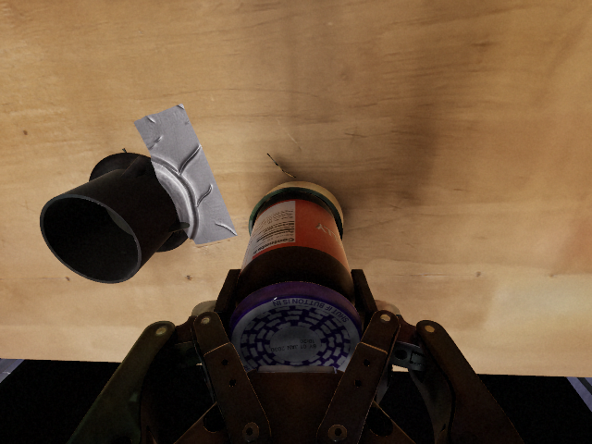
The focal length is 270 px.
Question: The black holder @ (131, 220): more than 29 cm from the lens or not?
Answer: No

Question: In terms of distance from the camera, does the point at (257, 348) exceed the tape roll @ (338, 212)?
Answer: No

Question: Find the distance between the point at (518, 309) and the camera. Tell me briefly.
Answer: Roughly 27.3 cm from the viewpoint.

Question: closer to camera: the point at (279, 316) or the point at (393, 225)? Tell me briefly.
Answer: That's the point at (279, 316).

Question: Give me the depth of the point at (526, 294). Tell me briefly.
Answer: Roughly 26.4 cm.

Question: Now find how far the point at (257, 348) is from the black holder @ (131, 220). Tell me briefly.
Answer: That's roughly 13.7 cm.

Question: What's the distance to the point at (480, 265) from the camera position? Tell me briefly.
Answer: About 25.5 cm.

Question: what depth is the point at (239, 231) at
Tell me briefly.
Answer: I'd estimate 26.6 cm.

